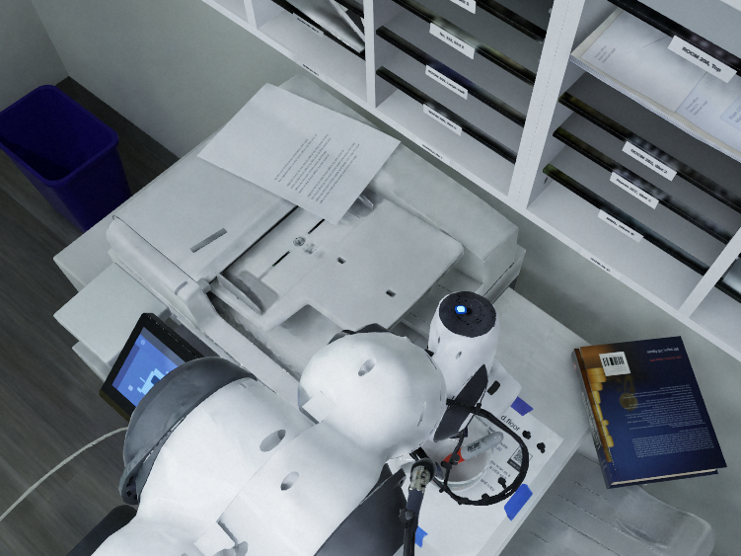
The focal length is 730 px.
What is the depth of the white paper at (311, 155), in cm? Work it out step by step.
Real span ≈ 28.3 cm
Edge pixels: (233, 116), (368, 183)
Span in pixels = √((368 − 233)² + (183 − 116)²) = 151 px
Distance from the camera = focal length × real span ÷ span in pixels = 730 × 28.3 ÷ 151 = 136.8 cm
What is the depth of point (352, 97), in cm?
104.2
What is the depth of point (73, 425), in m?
2.248
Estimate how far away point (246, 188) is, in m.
1.263
